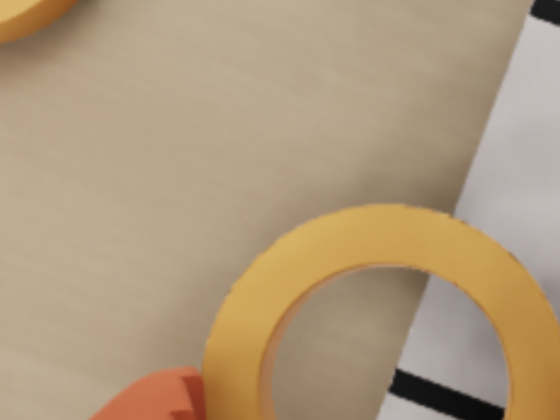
How far does the camera sit from the surface at (541, 25)? Give it in centimetres. Number only.
16.1
Would the orange circle at pixel (464, 263) be farther from the viewpoint than the surface at (546, 47)?
no
Depth to the surface at (345, 413), please. Give it in centimetres. Number only.
16.4
In the actual world, the surface at (473, 49) is how far from the orange circle at pixel (464, 263)? Give it in centimetres. Number only.
5.1
What's the camera's distance to the surface at (473, 49)? Give it in centimetres. Number only.
16.4
How far away does the surface at (427, 180) sit from the point where this was shot? Give it in centimetres. Number only.
16.4
Quick one: depth of the surface at (415, 358)? Give it in centimetres. Number only.
16.1
Depth to the surface at (478, 76), please. Give it in centimetres. Number only.
16.4
